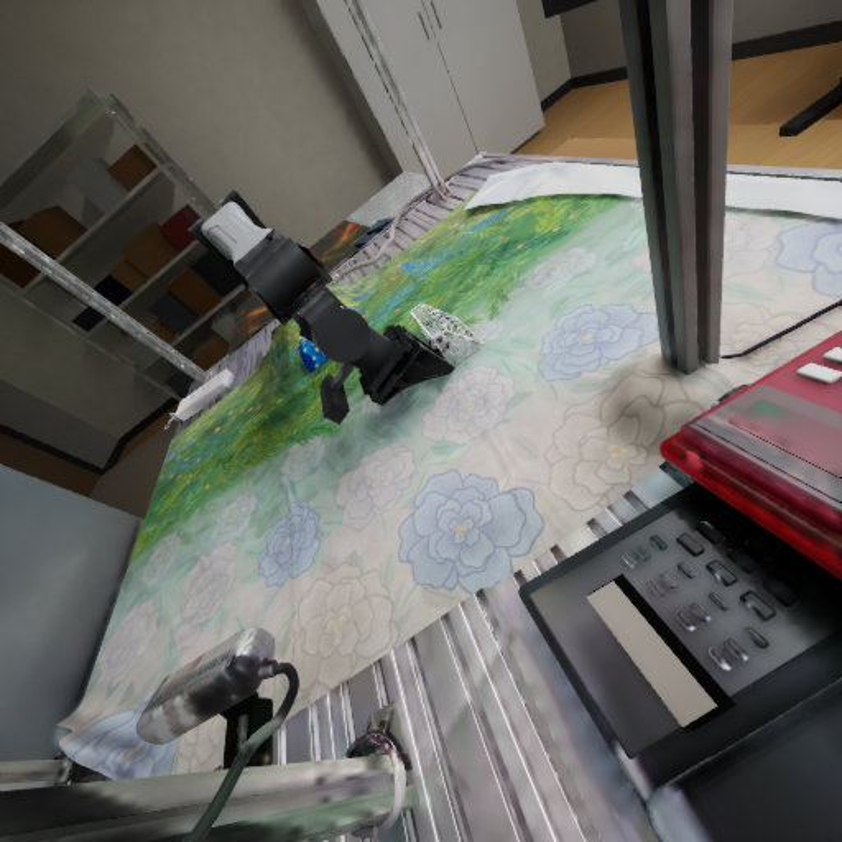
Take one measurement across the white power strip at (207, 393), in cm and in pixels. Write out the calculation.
Actual span ≈ 19.9 cm
Endpoints: (176, 416), (233, 375)
Span in pixels = √((233 - 176)² + (416 - 375)²) = 70 px
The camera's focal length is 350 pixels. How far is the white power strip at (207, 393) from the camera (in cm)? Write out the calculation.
Distance = focal length · actual span / span in pixels = 350 · 19.9 / 70 = 99.5 cm
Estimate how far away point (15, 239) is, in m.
0.831
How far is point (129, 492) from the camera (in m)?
1.082
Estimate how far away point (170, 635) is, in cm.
50.8
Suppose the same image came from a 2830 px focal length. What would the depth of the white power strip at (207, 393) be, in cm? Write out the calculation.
Distance = focal length · actual span / span in pixels = 2830 · 19.9 / 70 = 804.5 cm
